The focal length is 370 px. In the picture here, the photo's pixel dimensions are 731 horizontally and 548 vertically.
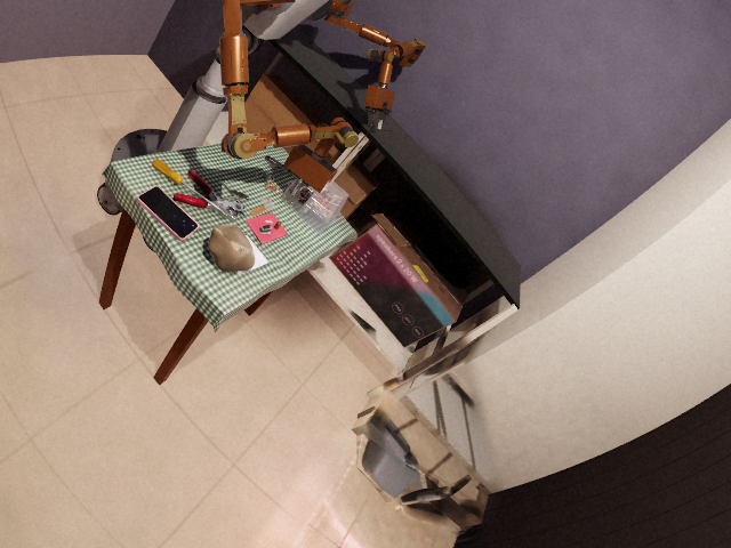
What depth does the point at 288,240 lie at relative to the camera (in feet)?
3.667

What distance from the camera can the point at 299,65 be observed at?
141.1 centimetres

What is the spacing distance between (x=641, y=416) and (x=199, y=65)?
11.457ft

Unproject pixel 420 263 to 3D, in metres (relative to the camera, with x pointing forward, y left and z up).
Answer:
(1.813, -0.276, 0.054)

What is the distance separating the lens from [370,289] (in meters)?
1.880

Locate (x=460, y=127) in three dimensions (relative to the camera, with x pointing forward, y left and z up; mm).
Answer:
(1744, -491, 756)

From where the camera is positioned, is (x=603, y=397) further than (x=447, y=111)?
No

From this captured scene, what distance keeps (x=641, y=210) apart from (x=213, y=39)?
2812mm

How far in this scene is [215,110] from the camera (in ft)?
4.027

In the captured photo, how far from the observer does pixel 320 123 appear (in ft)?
5.989

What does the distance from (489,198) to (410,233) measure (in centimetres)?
46.3

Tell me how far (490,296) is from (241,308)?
5.047 feet

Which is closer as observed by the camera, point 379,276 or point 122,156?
point 122,156

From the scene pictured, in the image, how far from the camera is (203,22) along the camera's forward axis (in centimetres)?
202.2

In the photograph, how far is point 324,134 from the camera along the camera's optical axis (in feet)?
3.234

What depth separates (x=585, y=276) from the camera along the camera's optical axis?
138.9cm

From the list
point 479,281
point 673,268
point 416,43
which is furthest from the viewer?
point 479,281
